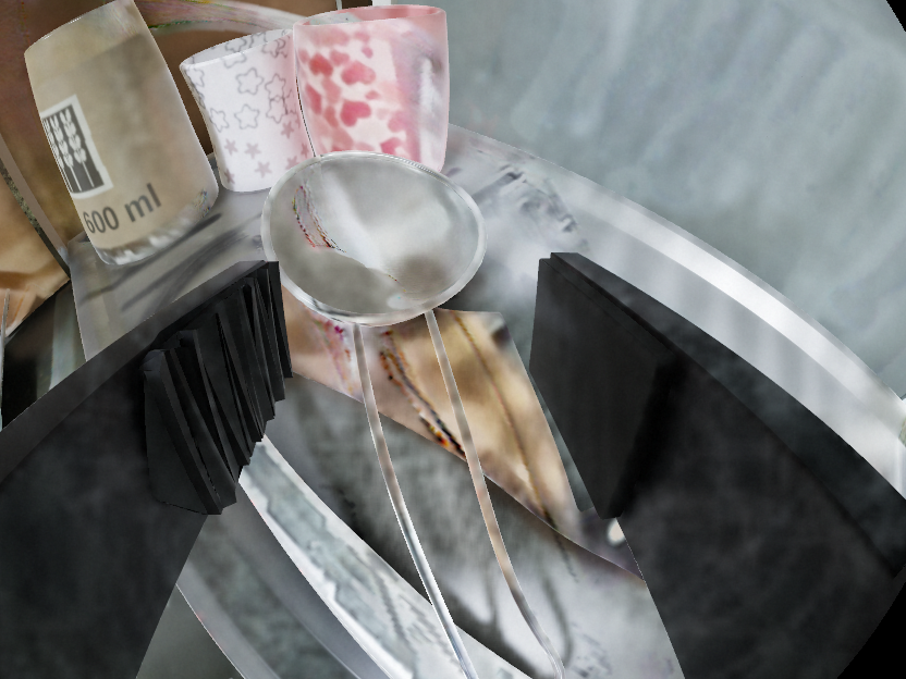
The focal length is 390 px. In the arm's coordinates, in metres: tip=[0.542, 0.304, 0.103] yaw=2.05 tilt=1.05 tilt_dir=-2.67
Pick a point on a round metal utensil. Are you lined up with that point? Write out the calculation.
Round metal utensil: pixel (366, 220)
Going straight down, the gripper lands at: (412, 401)
Gap right in the picture: about -0.018 m
Gap up in the picture: about 0.077 m
Picture right, in the arm's axes = (cos(yaw), sin(yaw)) = (cos(2.05), sin(2.05)) = (-0.461, 0.887)
Picture up, in the arm's axes = (-sin(yaw), cos(yaw)) = (-0.887, -0.461)
Move = gap right * picture right + gap up * picture up = -0.018 * (-0.461, 0.887) + 0.077 * (-0.887, -0.461) = (-0.060, -0.051) m
Target = tip + move = (0.542, 0.304) + (-0.060, -0.051) = (0.482, 0.253) m
Distance to move = sqrt((-0.060)^2 + (-0.051)^2) = 0.079 m
Lined up (within 0.02 m)? 0.079 >= 0.02, so no
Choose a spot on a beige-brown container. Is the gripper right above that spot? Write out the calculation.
Beige-brown container: pixel (158, 163)
Going straight down, the gripper lands at: (412, 401)
Gap right in the picture: about -0.122 m
Gap up in the picture: about 0.103 m
Picture right, in the arm's axes = (cos(yaw), sin(yaw)) = (cos(2.05), sin(2.05)) = (-0.461, 0.887)
Picture up, in the arm's axes = (-sin(yaw), cos(yaw)) = (-0.887, -0.461)
Move = gap right * picture right + gap up * picture up = -0.122 * (-0.461, 0.887) + 0.103 * (-0.887, -0.461) = (-0.035, -0.156) m
Target = tip + move = (0.542, 0.304) + (-0.035, -0.156) = (0.507, 0.148) m
Distance to move = sqrt((-0.035)^2 + (-0.156)^2) = 0.160 m
Lined up (within 0.02 m)? 0.160 >= 0.02, so no
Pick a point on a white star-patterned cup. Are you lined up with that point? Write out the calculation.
White star-patterned cup: pixel (252, 126)
Going straight down, the gripper lands at: (412, 401)
Gap right in the picture: about -0.082 m
Gap up in the picture: about 0.136 m
Picture right, in the arm's axes = (cos(yaw), sin(yaw)) = (cos(2.05), sin(2.05)) = (-0.461, 0.887)
Picture up, in the arm's axes = (-sin(yaw), cos(yaw)) = (-0.887, -0.461)
Move = gap right * picture right + gap up * picture up = -0.082 * (-0.461, 0.887) + 0.136 * (-0.887, -0.461) = (-0.083, -0.135) m
Target = tip + move = (0.542, 0.304) + (-0.083, -0.135) = (0.459, 0.169) m
Distance to move = sqrt((-0.083)^2 + (-0.135)^2) = 0.158 m
Lined up (within 0.02 m)? 0.158 >= 0.02, so no
